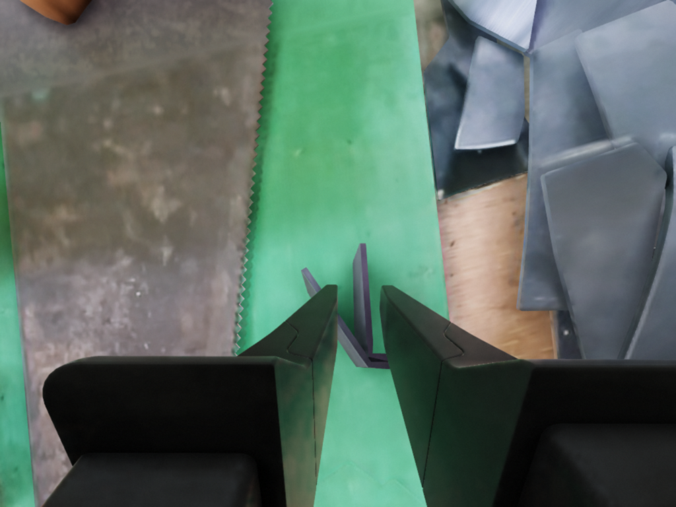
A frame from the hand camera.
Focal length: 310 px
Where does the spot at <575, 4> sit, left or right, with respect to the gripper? For the spot at <575, 4>, it's right.
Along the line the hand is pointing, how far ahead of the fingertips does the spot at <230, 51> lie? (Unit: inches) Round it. 3 in along the approach axis.
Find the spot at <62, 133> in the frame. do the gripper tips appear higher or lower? In the frame, the gripper tips appear lower than the spot at <62, 133>.
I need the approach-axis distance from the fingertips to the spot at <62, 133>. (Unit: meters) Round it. Estimated 0.06 m.
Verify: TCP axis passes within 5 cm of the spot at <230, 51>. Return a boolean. false
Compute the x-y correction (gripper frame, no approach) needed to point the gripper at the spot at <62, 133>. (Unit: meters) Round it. You'd move 0.14 m to the left and 0.06 m up.
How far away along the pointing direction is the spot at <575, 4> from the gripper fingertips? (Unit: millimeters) Around 74 mm to go.
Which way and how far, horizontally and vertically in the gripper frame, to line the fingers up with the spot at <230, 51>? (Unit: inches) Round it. In the gripper's own frame, pointing the fingers straight at the spot at <230, 51> calls for a shift of 2 in to the left and 4 in up.
